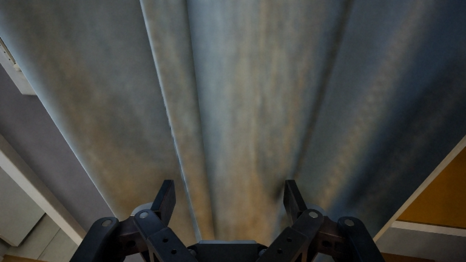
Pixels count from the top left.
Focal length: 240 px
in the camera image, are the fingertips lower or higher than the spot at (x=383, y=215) Higher
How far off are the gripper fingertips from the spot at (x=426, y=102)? 19.0 centimetres
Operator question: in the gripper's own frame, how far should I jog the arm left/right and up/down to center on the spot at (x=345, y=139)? Right by 9.6 centimetres and up by 3.3 centimetres
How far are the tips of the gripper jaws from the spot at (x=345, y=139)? 10.2 centimetres
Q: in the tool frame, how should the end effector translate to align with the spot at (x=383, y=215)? Right by 18.7 centimetres and down by 9.0 centimetres
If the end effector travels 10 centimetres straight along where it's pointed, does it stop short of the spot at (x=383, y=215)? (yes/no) No
